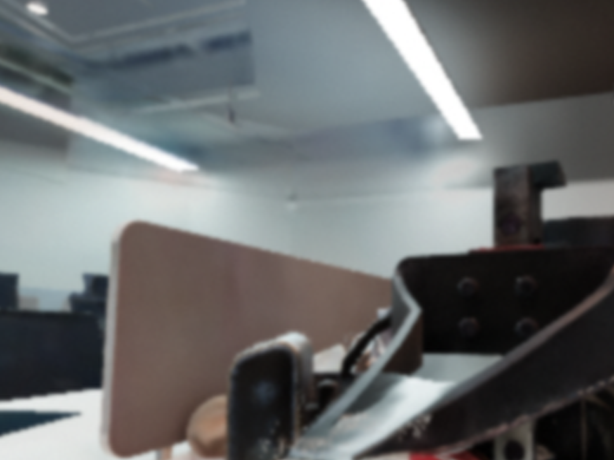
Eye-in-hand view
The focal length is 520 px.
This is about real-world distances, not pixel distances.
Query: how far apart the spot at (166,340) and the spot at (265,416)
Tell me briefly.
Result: roughly 66.0 cm
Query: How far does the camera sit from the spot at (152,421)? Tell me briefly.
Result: Its depth is about 75.6 cm.
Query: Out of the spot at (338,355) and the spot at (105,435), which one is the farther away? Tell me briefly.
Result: The spot at (338,355) is farther.
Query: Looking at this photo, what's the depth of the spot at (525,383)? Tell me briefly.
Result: About 7.7 cm.
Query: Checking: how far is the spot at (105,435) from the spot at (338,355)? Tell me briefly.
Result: It comes to 33.2 cm.
